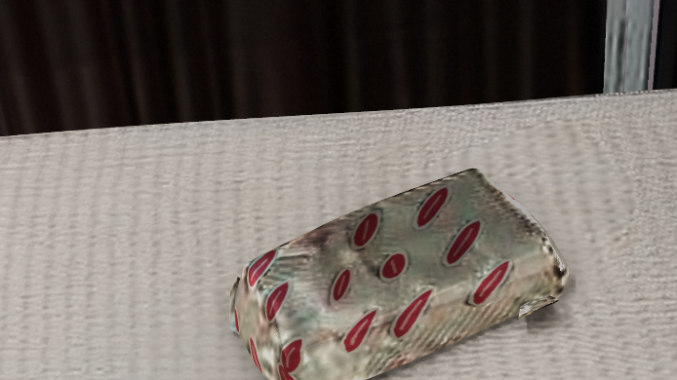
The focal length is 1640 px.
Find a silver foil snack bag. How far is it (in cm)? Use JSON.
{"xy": [457, 255], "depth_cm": 80.0}
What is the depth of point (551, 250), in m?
0.806
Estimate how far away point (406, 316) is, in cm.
78.2
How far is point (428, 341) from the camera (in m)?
0.793
